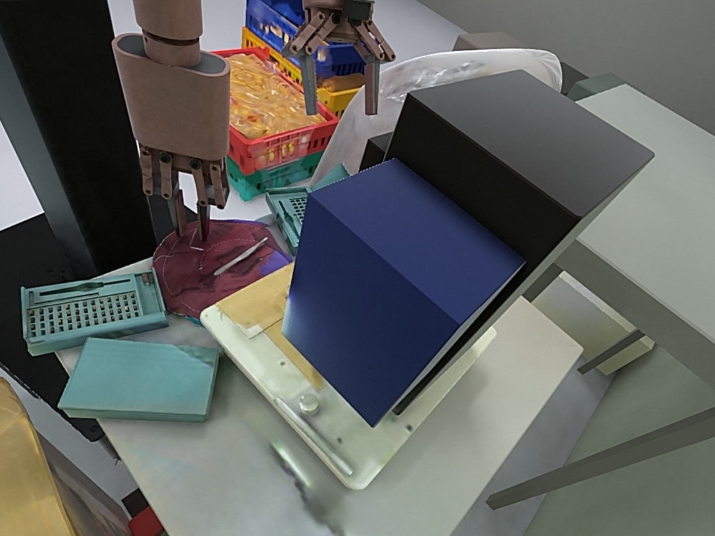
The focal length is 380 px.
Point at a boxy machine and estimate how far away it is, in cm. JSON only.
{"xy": [362, 385], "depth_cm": 23.6}
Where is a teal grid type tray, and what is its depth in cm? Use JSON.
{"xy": [37, 300], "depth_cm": 37.4}
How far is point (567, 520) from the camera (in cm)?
100.8
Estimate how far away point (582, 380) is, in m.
1.569
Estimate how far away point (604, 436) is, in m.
1.240
